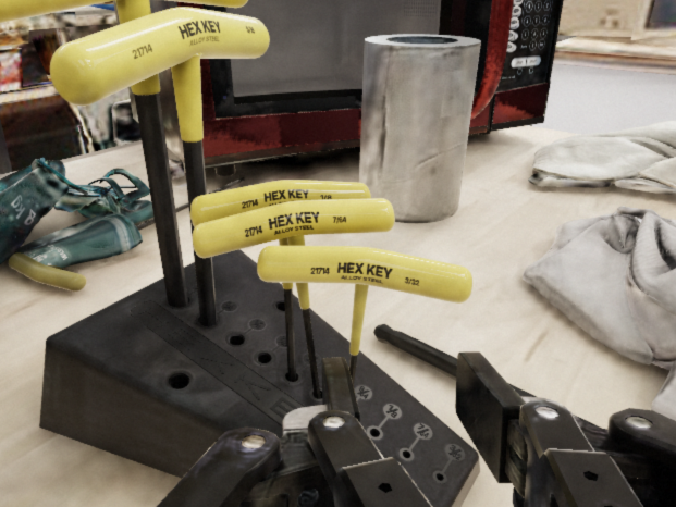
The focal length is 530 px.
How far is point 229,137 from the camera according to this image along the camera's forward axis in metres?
0.520

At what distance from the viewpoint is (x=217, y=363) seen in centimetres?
25.6

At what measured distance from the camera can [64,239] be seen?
16.68 inches

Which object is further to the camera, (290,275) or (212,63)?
(212,63)

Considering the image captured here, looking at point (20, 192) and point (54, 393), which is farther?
point (20, 192)

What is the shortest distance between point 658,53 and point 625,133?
137.9 cm

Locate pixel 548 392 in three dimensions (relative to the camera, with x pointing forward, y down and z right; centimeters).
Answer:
(29.6, 7.7, 11.6)

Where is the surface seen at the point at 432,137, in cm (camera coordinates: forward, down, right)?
(45.7, -9.9, 8.1)

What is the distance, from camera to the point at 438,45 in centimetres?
43.1

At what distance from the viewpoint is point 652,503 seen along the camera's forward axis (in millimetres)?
119

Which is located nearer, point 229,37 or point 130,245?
point 229,37

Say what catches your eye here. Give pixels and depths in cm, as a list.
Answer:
- dark teal bag (111,235): 42.3 cm
- silver metal cylinder (415,136): 45.6 cm

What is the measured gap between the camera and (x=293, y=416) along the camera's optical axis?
133 millimetres

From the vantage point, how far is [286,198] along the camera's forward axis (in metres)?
0.223

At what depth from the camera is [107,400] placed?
0.245m

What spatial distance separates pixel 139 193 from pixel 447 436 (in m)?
0.334

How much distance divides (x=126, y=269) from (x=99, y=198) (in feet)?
0.229

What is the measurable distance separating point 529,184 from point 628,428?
20.01 inches
